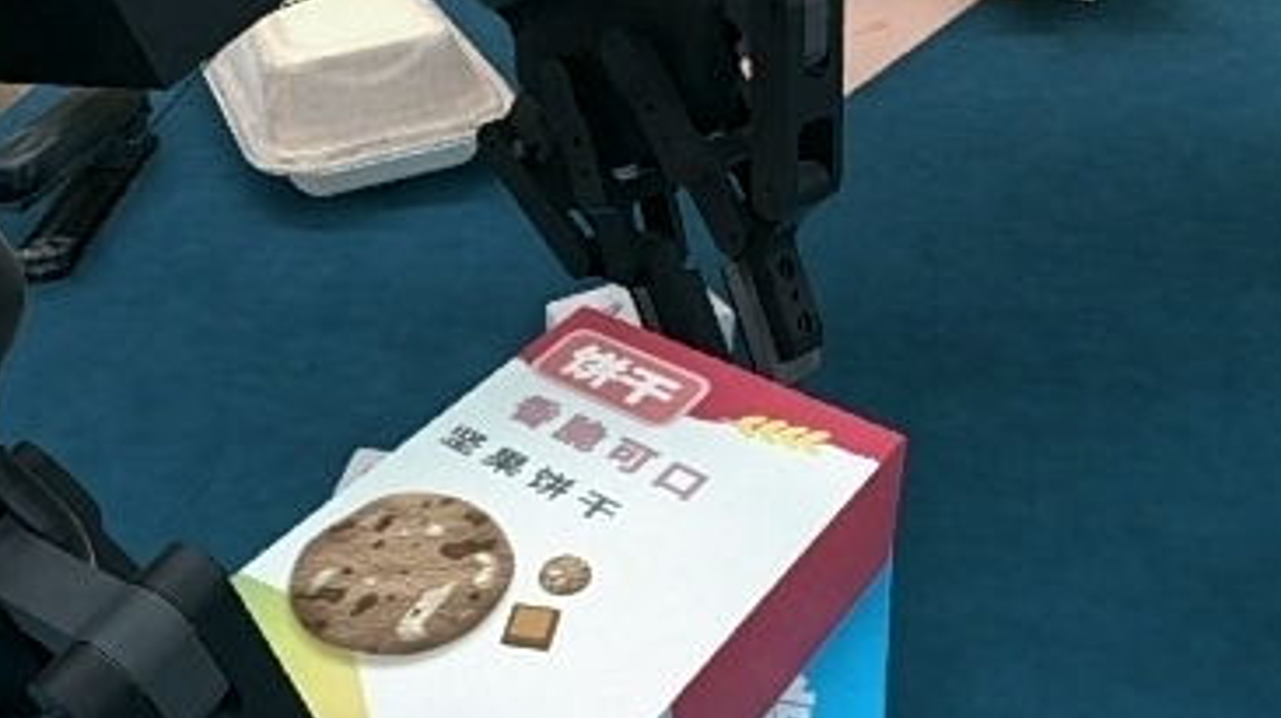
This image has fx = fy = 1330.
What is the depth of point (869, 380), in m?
0.501
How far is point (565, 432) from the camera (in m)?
0.342
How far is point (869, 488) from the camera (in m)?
0.329
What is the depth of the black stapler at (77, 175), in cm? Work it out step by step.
Actual size ≈ 5.5 cm
Endpoints: (32, 115), (110, 220)
Apparent size = √((110 - 32)² + (220 - 115)²) = 131 px
Distance = focal length · actual size / apparent size = 1330 · 5.5 / 131 = 55.8 cm
